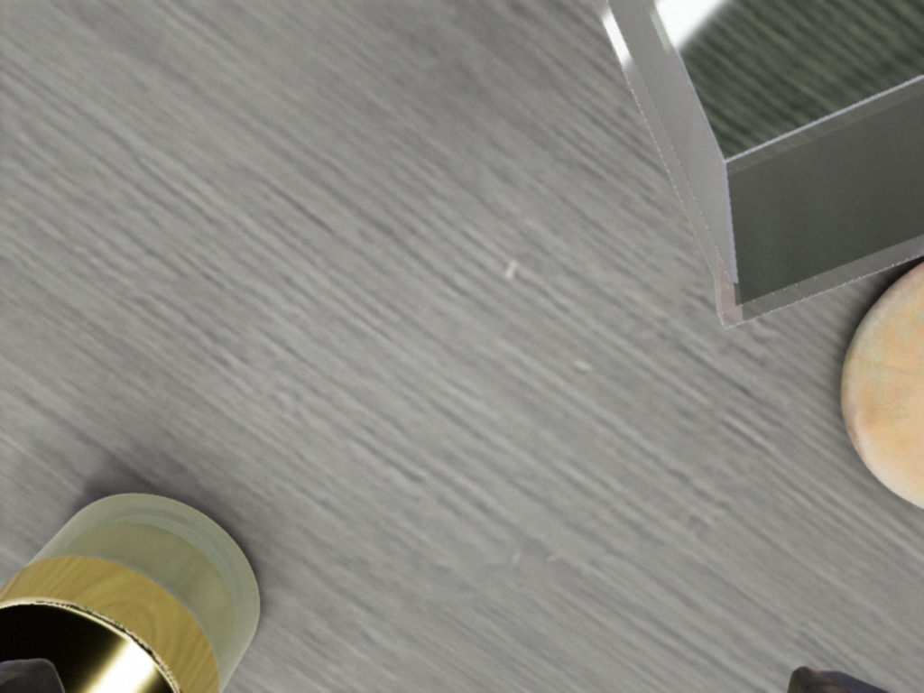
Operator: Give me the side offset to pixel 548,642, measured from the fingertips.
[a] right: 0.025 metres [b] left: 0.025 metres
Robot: a
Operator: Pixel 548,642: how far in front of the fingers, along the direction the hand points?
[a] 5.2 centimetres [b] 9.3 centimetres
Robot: b
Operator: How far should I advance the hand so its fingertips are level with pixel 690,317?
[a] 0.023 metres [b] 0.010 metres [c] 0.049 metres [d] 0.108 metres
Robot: d
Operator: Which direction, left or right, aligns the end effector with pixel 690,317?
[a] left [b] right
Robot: b
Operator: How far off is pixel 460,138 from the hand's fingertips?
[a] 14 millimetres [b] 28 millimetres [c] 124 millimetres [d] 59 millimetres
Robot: c
